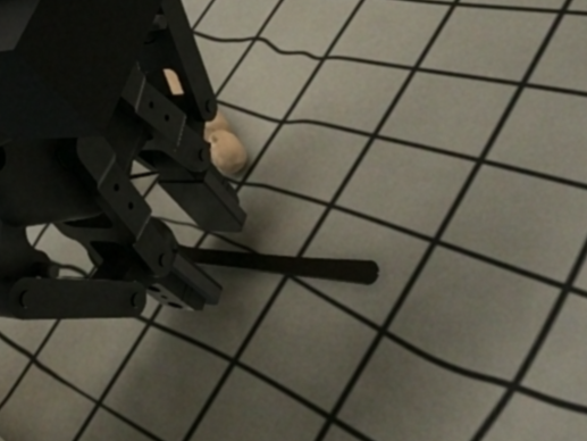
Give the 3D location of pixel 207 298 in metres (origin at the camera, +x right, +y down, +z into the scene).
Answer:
(-0.034, 0.030, 0.296)

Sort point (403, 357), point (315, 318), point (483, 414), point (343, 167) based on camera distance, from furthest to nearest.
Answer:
point (343, 167) → point (315, 318) → point (403, 357) → point (483, 414)

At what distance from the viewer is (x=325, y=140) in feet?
1.093

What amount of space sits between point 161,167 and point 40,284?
85mm

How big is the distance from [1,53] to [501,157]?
0.690ft

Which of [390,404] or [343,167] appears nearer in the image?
[390,404]

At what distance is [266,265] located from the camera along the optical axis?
0.308 m

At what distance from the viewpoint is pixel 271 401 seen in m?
0.278

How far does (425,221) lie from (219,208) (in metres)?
0.080

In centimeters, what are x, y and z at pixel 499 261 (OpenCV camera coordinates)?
(7.2, 1.4, 27.0)

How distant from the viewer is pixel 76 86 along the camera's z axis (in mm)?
136

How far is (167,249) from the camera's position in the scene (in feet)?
0.873

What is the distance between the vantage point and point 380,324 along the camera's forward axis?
276 mm

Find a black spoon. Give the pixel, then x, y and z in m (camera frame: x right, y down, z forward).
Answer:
[296, 268], at (0.001, 0.019, 0.301)

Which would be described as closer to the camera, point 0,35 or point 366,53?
point 0,35

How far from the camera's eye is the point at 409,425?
253 mm

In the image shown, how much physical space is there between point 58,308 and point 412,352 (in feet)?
0.396

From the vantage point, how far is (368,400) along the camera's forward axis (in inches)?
10.35
